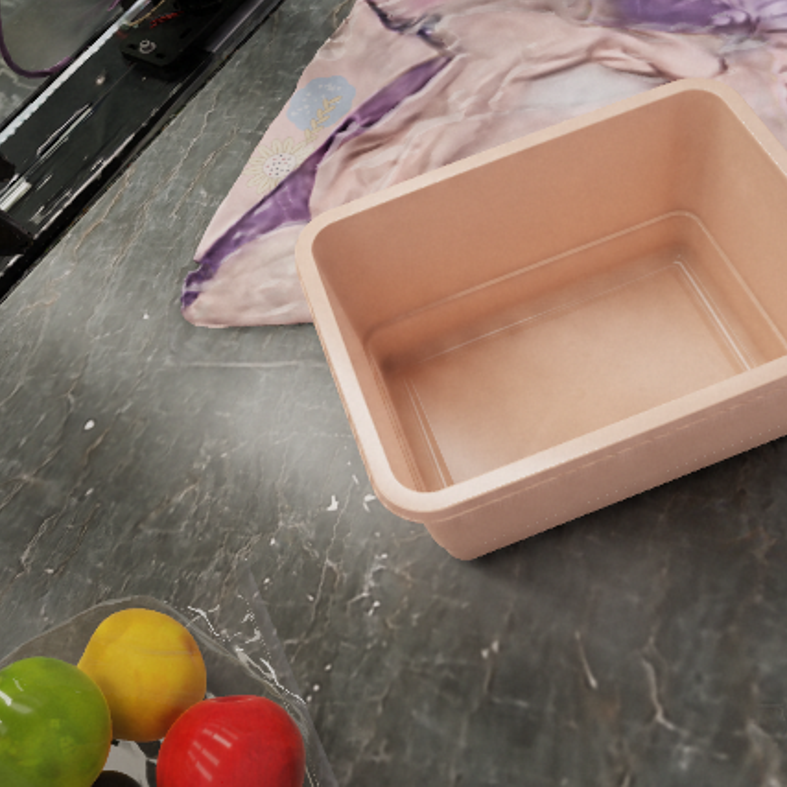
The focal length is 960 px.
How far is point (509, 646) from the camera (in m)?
0.580
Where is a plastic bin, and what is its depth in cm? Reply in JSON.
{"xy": [544, 382], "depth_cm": 67.0}
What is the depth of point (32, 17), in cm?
99.8
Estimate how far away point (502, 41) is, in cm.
86.4
